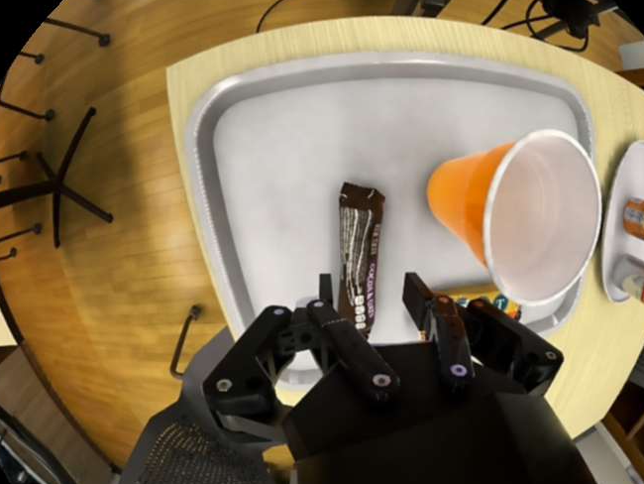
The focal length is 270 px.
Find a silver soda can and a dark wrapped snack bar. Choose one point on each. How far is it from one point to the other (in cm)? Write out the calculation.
Silver soda can: pixel (638, 283), depth ~ 20.0 cm
Dark wrapped snack bar: pixel (362, 252), depth ~ 20.1 cm
Offset in the image plane ~ 40.0 cm
Depth offset = 20.1 - 20.0 = 0.1 cm
Straight-line distance = sqrt(offset in the image plane**2 + depth offset**2) = sqrt(40.0**2 + 0.1**2) = 40.0 cm
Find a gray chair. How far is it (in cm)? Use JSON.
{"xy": [198, 411], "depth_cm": 65.8}
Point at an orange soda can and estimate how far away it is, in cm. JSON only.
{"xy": [634, 226], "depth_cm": 19.9}
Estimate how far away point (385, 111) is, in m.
0.183
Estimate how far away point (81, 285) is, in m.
0.966
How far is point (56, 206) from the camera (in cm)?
74.0
